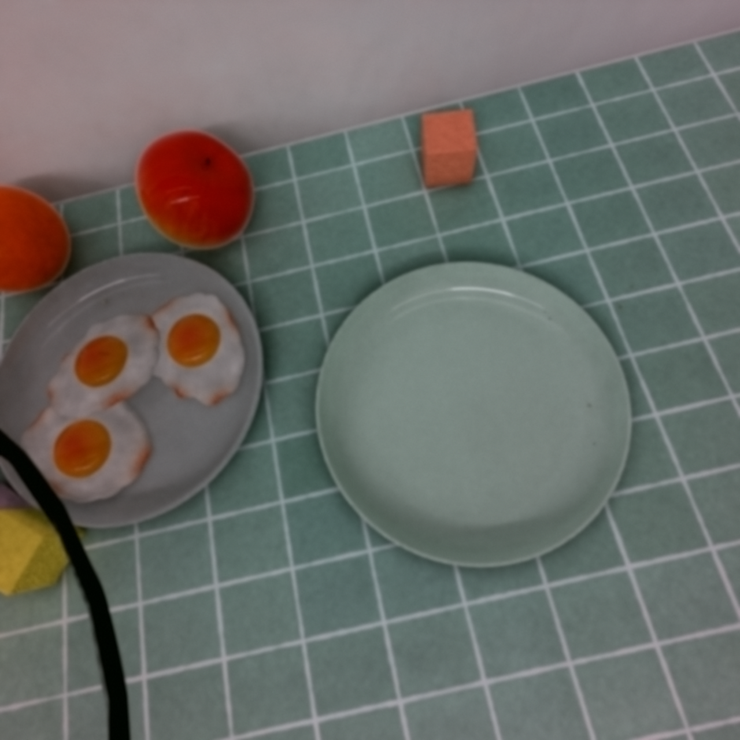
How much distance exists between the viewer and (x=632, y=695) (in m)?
0.233

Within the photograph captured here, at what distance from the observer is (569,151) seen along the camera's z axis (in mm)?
332

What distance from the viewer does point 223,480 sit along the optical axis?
0.285 meters

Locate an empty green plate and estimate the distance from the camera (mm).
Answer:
(470, 459), 271 mm

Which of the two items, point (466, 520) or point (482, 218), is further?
point (482, 218)

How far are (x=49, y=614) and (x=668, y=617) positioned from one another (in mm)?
360

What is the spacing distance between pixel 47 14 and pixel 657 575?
1.506 feet

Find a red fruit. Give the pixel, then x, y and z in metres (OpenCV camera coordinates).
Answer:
[201, 167], at (-0.105, -0.126, 0.277)

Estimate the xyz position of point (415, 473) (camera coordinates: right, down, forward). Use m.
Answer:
(0.028, 0.063, 0.271)

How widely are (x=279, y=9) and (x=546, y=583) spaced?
1.222 ft

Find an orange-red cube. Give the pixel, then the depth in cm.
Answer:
(440, 143), 30.2 cm

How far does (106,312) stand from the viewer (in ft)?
1.059

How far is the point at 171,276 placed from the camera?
320mm

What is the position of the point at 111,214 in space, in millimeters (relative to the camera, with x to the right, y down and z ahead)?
(-205, -123, 353)

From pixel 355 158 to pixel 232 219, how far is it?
11.7 centimetres

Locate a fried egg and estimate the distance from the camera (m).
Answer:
(210, 337), 0.293 m

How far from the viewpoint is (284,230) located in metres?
0.334

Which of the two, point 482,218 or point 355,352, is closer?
point 355,352

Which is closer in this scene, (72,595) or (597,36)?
(72,595)

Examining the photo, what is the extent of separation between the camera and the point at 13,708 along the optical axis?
258 millimetres

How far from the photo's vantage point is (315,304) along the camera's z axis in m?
0.314
